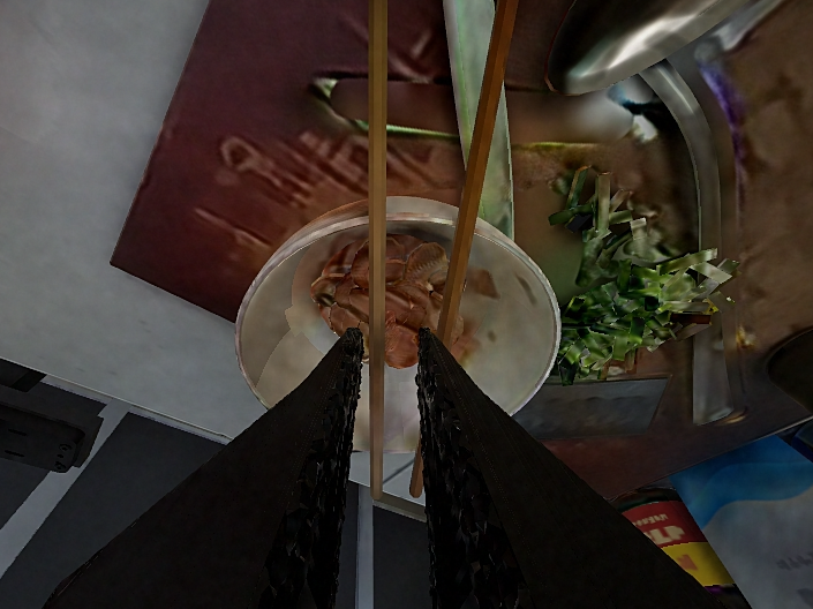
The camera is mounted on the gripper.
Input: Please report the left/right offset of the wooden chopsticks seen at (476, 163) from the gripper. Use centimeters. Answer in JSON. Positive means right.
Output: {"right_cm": 2.3}
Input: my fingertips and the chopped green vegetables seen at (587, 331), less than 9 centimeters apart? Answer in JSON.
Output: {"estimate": false}
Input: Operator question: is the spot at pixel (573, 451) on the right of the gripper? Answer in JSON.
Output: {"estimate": true}
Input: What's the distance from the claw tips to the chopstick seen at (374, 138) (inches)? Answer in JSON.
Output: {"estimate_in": 2.5}
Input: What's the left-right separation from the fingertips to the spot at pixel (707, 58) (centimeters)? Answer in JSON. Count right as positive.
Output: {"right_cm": 13.4}
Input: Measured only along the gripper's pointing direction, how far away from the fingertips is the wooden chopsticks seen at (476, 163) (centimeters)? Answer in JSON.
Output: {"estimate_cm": 2.0}
